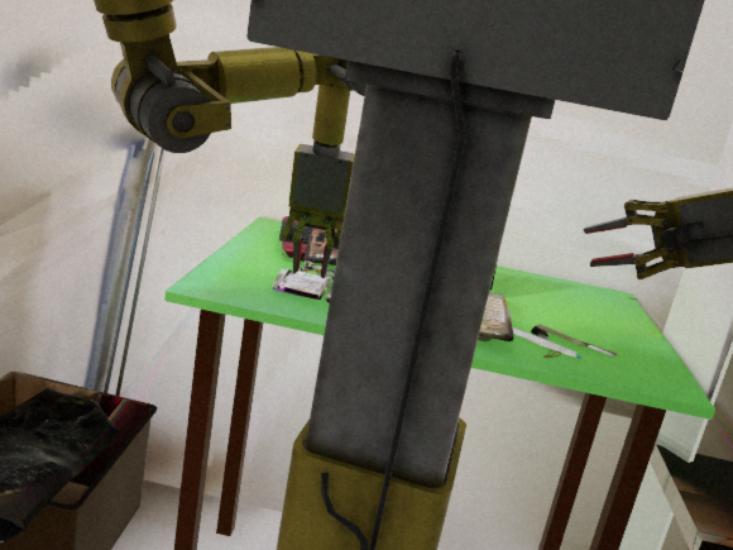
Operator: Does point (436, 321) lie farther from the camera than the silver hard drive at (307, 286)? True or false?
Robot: false
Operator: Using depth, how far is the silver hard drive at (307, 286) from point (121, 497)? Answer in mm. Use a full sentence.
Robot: In the real scene, the silver hard drive at (307, 286) and point (121, 497) are separated by 752 millimetres, point to point.
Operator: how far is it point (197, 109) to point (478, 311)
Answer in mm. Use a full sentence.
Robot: The distance from point (197, 109) to point (478, 311) is 397 millimetres.
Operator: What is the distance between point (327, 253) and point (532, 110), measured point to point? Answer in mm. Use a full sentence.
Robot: Measured in 3D, the distance from point (327, 253) to point (532, 110) is 706 millimetres.
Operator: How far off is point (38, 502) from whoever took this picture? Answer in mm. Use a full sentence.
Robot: The range from the camera to point (38, 502) is 1269 millimetres.
